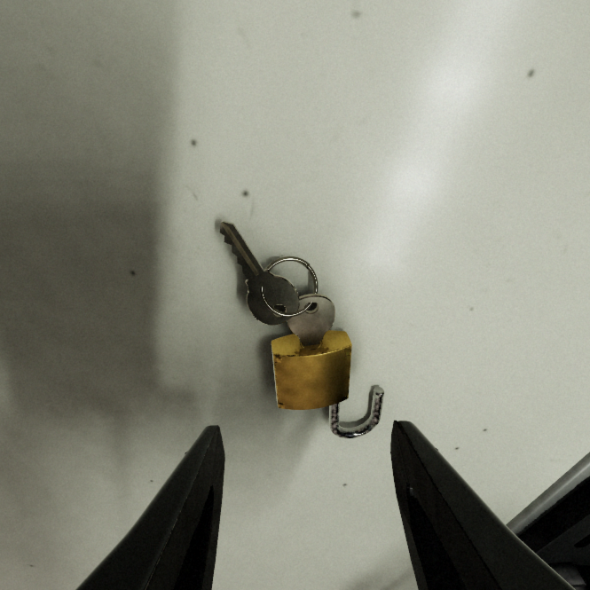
Tell me the distance between the gold padlock at 296,365 and the keys at 260,292.
=> 0.025 meters
Is the keys at 260,292 less than 0.2 meters from the camera?
=> Yes
Depth ordering question: the surface at 73,398 in front of the gold padlock at 296,365 relative to the camera?
=> No
